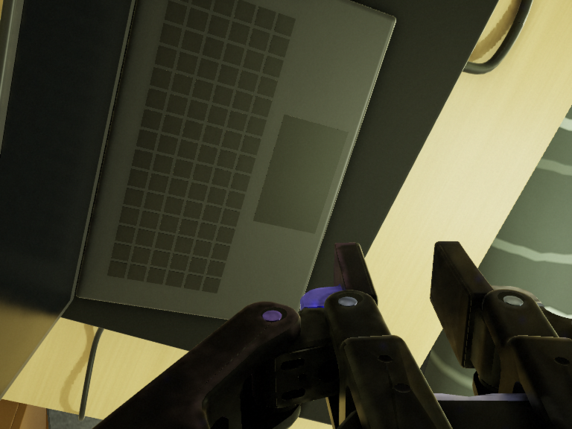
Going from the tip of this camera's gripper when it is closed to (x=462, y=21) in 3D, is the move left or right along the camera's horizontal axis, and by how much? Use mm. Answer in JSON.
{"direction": "right", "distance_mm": 141}

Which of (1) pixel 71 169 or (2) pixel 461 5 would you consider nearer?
(1) pixel 71 169

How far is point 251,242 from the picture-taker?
0.539m

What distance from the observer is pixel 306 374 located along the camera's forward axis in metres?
0.118

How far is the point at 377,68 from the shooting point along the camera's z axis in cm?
50.9

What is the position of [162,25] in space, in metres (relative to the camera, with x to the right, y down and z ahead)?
(-0.105, -0.161, 0.453)

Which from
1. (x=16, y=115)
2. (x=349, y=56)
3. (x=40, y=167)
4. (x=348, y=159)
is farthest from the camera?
(x=348, y=159)

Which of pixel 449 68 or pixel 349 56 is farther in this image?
pixel 449 68

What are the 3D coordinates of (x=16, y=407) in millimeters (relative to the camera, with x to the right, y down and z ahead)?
(-656, 471, 1291)

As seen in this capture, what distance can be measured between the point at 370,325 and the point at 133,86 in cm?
40.6

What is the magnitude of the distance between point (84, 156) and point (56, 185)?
0.187ft

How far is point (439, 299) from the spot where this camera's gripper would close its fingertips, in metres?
0.017

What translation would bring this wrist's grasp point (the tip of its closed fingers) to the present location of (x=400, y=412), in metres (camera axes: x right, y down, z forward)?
(-0.018, 0.012, -0.090)

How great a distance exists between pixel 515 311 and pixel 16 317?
32.6 cm

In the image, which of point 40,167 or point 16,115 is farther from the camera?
point 40,167

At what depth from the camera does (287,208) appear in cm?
53.5

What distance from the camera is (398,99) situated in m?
0.540

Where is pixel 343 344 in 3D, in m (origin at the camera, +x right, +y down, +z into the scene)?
(0.011, 0.025, 0.101)

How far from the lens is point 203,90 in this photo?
1.566ft

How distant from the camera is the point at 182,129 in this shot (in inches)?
19.10

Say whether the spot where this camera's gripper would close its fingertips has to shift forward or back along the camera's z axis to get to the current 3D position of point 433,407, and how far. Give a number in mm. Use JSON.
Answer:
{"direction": "back", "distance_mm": 88}

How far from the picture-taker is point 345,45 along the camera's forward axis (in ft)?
1.621

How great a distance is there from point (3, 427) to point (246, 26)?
3.872 feet

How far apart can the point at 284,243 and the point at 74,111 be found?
0.850 feet

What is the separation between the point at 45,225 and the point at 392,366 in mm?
321

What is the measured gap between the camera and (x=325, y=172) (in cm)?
53.1

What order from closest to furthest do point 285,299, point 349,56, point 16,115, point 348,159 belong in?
point 16,115 < point 349,56 < point 348,159 < point 285,299
